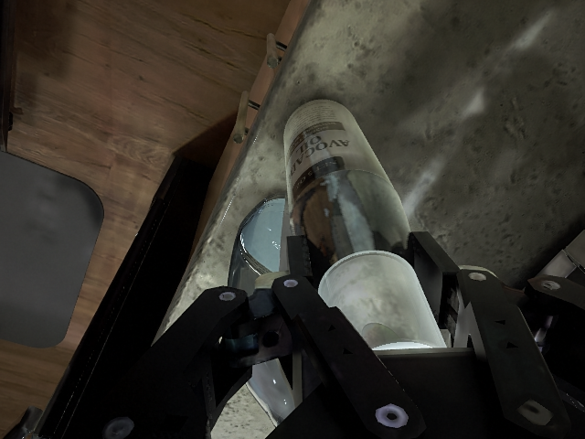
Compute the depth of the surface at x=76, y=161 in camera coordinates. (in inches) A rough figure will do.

Depth: 47 inches.

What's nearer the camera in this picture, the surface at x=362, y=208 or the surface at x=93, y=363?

The surface at x=362, y=208 is nearer.

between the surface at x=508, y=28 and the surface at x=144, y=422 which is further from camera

That would be the surface at x=508, y=28.

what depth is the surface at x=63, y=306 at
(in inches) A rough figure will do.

I'd say 57 inches.

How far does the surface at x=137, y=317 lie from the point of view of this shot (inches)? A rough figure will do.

About 26 inches from the camera.

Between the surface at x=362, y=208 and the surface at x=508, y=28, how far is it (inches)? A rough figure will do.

Approximately 8 inches.

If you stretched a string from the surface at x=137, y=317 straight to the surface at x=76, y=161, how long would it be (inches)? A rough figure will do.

29 inches or so.

